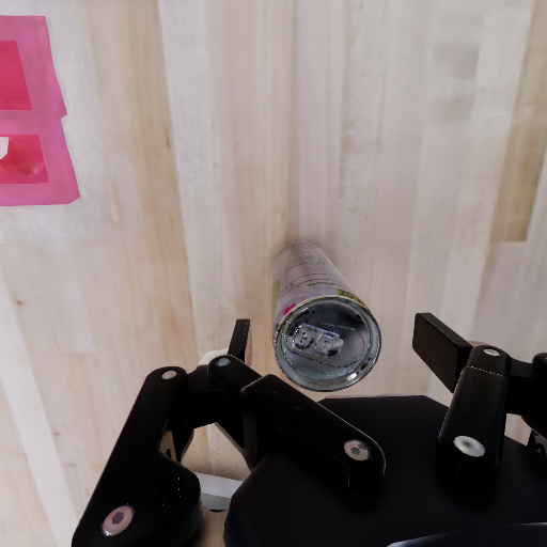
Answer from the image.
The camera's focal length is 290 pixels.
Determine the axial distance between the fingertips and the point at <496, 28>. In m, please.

0.108 m along the approach axis.

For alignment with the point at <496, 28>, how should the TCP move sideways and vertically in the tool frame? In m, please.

Translate 0.135 m to the right and 0.186 m up.

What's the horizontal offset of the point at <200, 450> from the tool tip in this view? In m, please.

0.112 m to the left to line up with the point at <200, 450>.

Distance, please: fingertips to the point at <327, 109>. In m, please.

I estimate 0.170 m.

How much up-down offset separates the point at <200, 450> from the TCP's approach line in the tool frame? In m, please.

Estimate: 0.208 m down.

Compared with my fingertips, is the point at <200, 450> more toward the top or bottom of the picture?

The point at <200, 450> is closer to the bottom edge than the fingertips.

